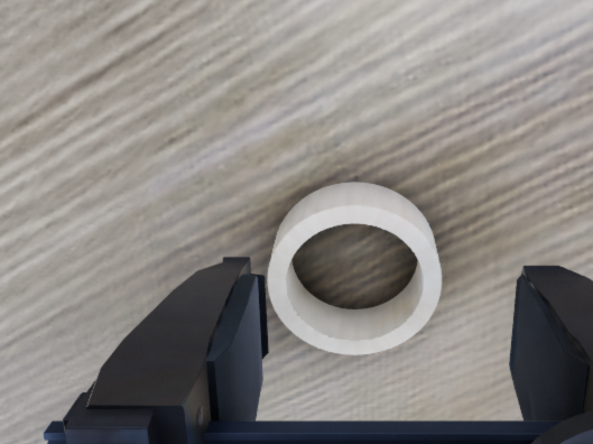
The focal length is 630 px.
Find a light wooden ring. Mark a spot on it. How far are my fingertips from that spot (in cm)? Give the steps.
Where the fingertips would meet: at (388, 314), depth ≈ 12.8 cm
Light wooden ring: at (418, 296), depth ≈ 15.3 cm
Forward = object depth - fingertip depth = 15.3 - 12.8 = 2.5 cm
Right of the fingertips ≈ 0.9 cm
Down from the fingertips ≈ 0.0 cm
Straight-line distance = sqrt(forward^2 + right^2 + down^2) = sqrt(2.5^2 + 0.9^2 + 0.0^2) = 2.7 cm
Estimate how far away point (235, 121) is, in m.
0.148
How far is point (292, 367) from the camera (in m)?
0.178
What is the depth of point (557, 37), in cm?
14.0
